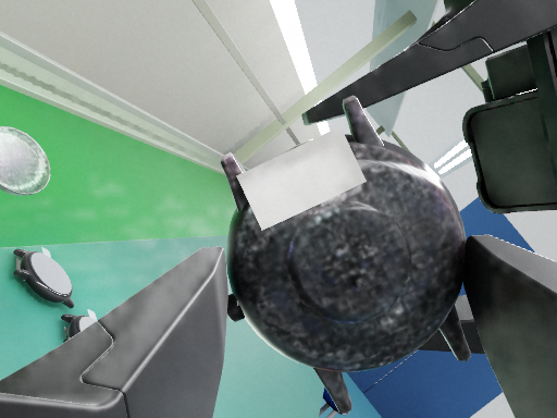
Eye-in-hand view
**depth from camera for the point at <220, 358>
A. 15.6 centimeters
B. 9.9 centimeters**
B

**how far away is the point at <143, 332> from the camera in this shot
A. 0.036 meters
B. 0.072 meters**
B

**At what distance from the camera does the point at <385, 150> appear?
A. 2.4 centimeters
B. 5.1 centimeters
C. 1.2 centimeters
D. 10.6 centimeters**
D

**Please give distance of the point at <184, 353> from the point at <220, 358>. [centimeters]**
2.1 centimeters

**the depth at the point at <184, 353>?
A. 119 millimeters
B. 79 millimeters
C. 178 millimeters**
B

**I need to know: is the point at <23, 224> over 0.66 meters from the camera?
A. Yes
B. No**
B

